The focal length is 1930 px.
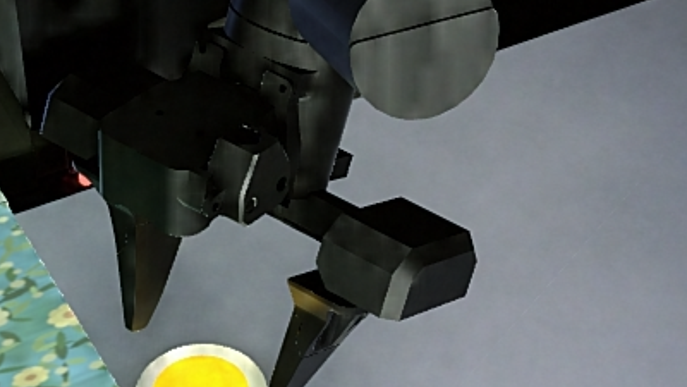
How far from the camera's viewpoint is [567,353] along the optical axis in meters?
0.85

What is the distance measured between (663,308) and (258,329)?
0.18m

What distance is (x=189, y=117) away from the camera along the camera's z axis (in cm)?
72.5

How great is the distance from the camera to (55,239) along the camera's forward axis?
90.3 centimetres

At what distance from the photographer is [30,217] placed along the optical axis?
91.4 centimetres

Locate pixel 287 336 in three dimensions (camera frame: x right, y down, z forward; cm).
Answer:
(-2.2, 5.7, 77.1)

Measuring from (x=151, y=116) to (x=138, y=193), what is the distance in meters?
0.03

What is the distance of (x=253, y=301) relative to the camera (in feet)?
2.87

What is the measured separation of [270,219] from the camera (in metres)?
0.92

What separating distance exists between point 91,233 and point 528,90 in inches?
9.36

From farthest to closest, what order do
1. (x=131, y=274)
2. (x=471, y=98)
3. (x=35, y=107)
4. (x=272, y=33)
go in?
(x=35, y=107) > (x=471, y=98) > (x=131, y=274) > (x=272, y=33)

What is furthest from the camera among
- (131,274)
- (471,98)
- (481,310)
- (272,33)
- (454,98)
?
(471,98)

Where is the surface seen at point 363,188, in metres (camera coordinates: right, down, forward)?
(0.010, -0.002, 0.931)

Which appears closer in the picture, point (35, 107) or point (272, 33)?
point (272, 33)

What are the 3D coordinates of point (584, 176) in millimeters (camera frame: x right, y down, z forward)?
(118, -8, 939)

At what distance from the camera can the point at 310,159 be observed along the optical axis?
2.484 ft

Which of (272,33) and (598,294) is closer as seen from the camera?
(272,33)

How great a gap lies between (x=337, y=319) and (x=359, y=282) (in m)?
0.06

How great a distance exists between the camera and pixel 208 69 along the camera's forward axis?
75.0 cm

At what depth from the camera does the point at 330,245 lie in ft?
2.40

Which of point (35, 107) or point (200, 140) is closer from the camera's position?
point (200, 140)

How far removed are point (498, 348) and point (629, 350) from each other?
0.192 ft

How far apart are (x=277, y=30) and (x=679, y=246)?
26.5cm
